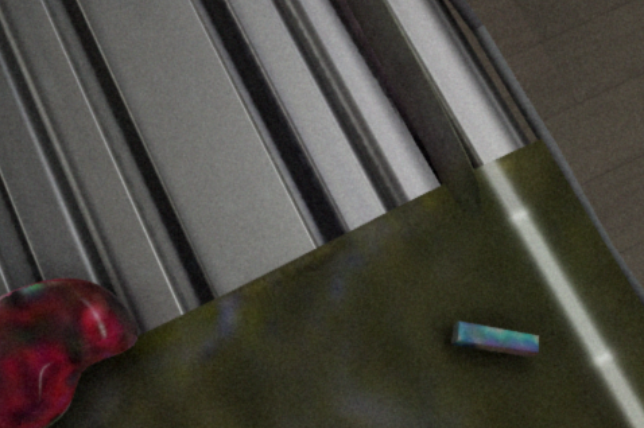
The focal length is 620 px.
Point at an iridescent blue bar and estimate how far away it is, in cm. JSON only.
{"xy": [469, 334], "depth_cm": 15.5}
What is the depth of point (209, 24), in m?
0.199
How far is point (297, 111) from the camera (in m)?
0.179
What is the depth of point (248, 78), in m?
0.194
